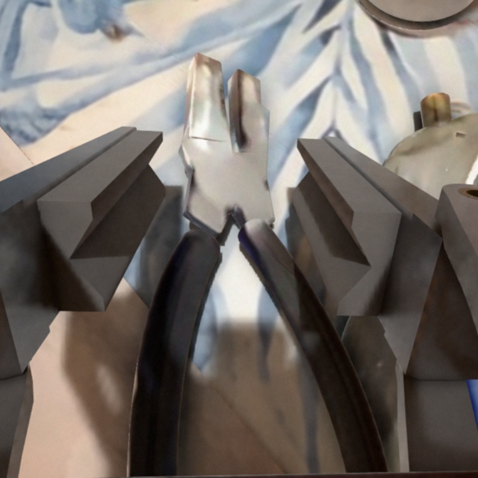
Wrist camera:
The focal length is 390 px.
<question>Is the gripper going to be short of the spot at pixel (x=58, y=78) even after moving 37 mm in the direction it points? (Y/N)</question>
<answer>Y</answer>
<question>Is the gripper going to be short of the spot at pixel (x=152, y=107) even after moving 40 mm in the direction it points? (Y/N)</question>
<answer>Y</answer>
<question>Is the gripper going to be short of the spot at pixel (x=83, y=68) even after moving 46 mm in the direction it points? (Y/N)</question>
<answer>Y</answer>
<question>Is the gripper going to be short of the black handled pliers seen at (x=214, y=168) even after moving 37 mm in the direction it points? (Y/N)</question>
<answer>N</answer>
<question>If I want the fingers aimed exactly at the black handled pliers seen at (x=214, y=168), how do I shift them without going forward?</question>
<answer>That's 6 mm to the left and 5 mm down.</answer>
<question>How far left or right should I steer the arm to line up with the spot at pixel (x=83, y=68)?</question>
<answer>Roughly 60 mm to the left.</answer>
<question>need to line the fingers up with the spot at pixel (x=58, y=78), which way, left or right?</question>
<answer>Confirmed: left.</answer>
